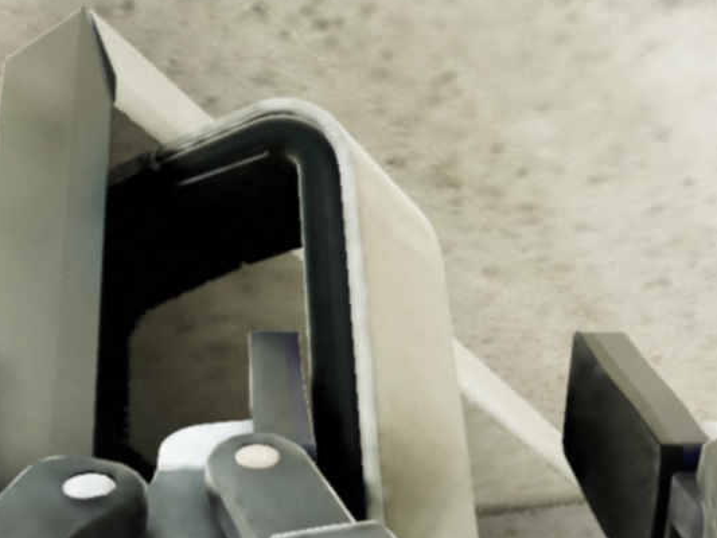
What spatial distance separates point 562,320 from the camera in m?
0.370

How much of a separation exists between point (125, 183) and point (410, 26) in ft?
0.307

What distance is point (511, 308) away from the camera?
0.361 metres

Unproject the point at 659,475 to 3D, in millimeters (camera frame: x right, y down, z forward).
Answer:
(36, 25, 137)

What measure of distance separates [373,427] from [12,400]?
2.35 inches

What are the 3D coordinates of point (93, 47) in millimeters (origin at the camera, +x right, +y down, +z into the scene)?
(-47, -39, 196)

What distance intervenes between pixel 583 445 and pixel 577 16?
120 mm

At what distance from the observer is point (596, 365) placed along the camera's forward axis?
0.523ft

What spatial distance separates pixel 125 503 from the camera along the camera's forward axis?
0.112 m

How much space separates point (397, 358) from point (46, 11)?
12.7cm

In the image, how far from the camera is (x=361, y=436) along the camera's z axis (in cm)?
14.5

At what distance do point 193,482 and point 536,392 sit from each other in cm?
29.9

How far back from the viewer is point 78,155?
0.604 feet

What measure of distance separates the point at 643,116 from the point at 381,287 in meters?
0.146

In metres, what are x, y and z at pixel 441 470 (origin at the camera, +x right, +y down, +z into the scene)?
(0.012, 0.029, 0.159)

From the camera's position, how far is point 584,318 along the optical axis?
1.211 feet

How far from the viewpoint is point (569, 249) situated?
33.3 cm

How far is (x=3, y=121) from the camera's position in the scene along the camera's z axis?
203 mm
